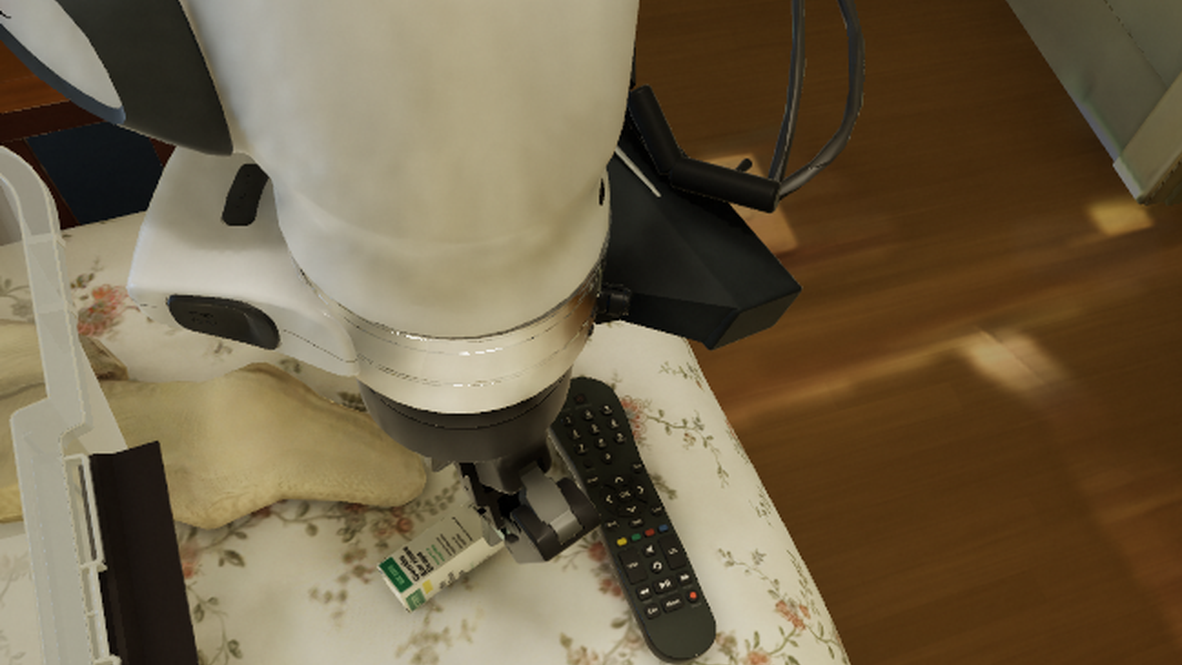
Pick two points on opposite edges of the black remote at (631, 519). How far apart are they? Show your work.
Physical size ≈ 4.2 cm
Edges: (599, 535), (662, 505)
Apparent size = √((662 − 599)² + (535 − 505)²) = 70 px
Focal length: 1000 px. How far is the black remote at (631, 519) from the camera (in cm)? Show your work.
Distance = focal length × physical size ÷ apparent size = 1000 × 4.2 ÷ 70 = 60.0 cm
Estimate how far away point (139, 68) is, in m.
0.204
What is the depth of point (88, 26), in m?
0.195
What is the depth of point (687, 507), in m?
0.636
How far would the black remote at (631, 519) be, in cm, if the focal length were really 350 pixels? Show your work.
Distance = focal length × physical size ÷ apparent size = 350 × 4.2 ÷ 70 = 21.0 cm
